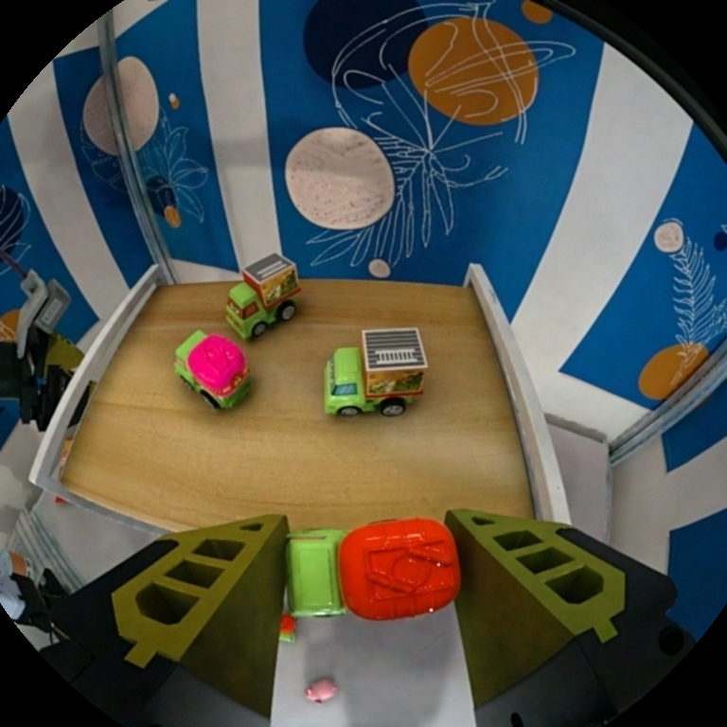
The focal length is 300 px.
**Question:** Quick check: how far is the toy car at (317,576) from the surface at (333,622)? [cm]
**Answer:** 42.1

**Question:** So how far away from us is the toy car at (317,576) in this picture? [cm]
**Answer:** 5.9

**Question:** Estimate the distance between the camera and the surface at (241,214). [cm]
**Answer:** 48.8

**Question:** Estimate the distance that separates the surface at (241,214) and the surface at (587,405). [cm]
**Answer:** 78.8

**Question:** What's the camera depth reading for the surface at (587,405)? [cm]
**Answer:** 49.9

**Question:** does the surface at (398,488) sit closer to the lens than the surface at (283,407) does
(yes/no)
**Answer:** yes

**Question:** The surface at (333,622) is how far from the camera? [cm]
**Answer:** 32.3

